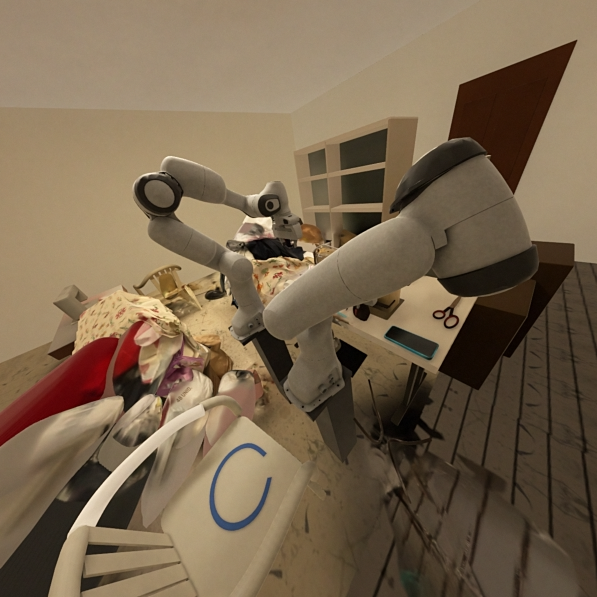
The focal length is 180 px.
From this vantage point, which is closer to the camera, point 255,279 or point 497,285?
point 497,285

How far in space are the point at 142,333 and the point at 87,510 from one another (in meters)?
0.675

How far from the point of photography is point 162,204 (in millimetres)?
518

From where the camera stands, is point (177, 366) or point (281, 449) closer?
point (281, 449)

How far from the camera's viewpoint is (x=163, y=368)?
1035 mm

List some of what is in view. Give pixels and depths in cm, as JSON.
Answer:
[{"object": "phone", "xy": [415, 347], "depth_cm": 67.2}, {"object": "blue curved strip", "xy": [232, 526], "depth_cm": 64.5}, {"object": "purple scrap", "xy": [166, 386], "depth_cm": 107.9}]

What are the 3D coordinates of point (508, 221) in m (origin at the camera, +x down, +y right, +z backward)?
(-0.089, 0.243, -0.213)

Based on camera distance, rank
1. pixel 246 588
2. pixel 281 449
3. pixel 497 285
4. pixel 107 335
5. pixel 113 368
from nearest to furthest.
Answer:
pixel 497 285
pixel 246 588
pixel 281 449
pixel 113 368
pixel 107 335

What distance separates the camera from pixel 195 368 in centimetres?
122.4

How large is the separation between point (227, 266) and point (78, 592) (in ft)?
2.704

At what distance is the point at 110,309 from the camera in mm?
1151

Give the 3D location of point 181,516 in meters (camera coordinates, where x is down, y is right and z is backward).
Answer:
(0.815, -0.438, -0.690)

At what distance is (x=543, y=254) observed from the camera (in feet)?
3.586

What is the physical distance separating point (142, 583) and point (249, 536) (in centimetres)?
28.6

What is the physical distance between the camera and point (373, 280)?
259 millimetres

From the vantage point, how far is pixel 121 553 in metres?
0.498

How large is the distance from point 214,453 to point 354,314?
90.6cm

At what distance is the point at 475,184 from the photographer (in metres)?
0.217
